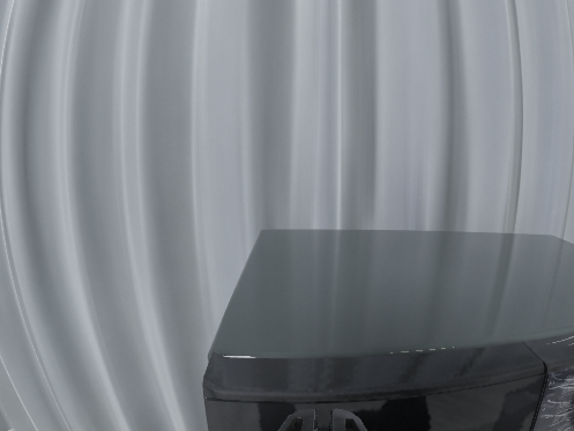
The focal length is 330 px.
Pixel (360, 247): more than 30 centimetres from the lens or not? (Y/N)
Y

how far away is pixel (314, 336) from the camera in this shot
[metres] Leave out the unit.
0.206

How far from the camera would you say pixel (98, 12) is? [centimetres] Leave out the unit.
56.2

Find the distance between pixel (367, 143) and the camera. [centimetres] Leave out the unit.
68.5

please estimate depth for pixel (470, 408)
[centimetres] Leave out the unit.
14.4

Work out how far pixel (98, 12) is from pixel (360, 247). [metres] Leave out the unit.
0.745

